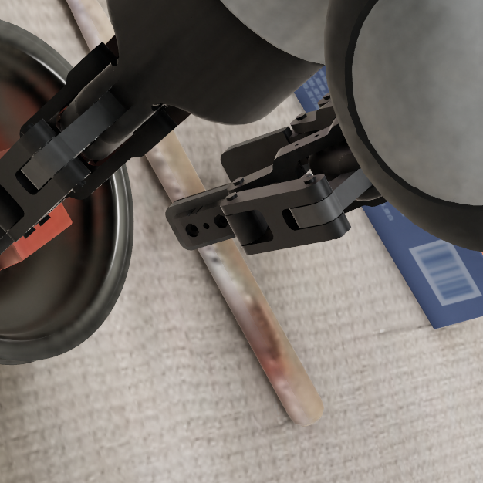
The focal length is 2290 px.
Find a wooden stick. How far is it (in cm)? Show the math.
Position in the image: (311, 403)
Opposite edges: (247, 340), (279, 323)
Size in pixels = √((279 − 247)² + (340 − 323)²) = 36 px
Actual size ≈ 1.6 cm
Depth = focal length × actual size / size in pixels = 2290 × 1.6 / 36 = 101.8 cm
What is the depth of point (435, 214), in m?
0.606
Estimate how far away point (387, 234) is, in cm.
114.9
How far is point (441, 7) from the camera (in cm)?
57.9
